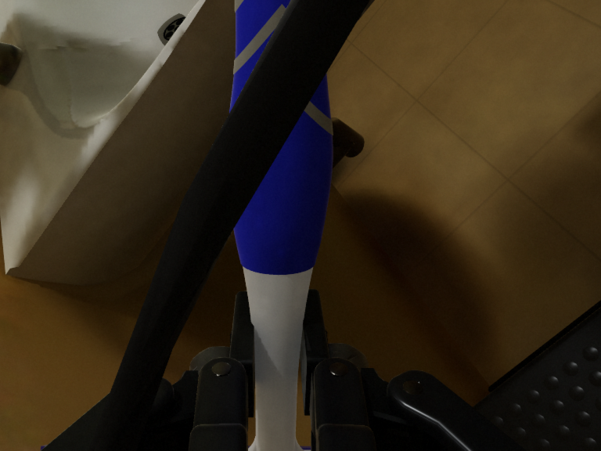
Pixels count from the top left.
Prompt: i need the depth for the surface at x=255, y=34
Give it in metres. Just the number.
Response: 0.120

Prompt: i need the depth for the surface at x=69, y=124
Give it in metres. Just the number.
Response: 0.380

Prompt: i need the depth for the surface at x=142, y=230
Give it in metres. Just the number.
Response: 0.412

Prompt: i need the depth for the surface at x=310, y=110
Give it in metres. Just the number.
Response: 0.127

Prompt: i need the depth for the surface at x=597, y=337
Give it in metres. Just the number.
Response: 0.436

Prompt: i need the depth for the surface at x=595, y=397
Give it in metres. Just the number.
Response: 0.425

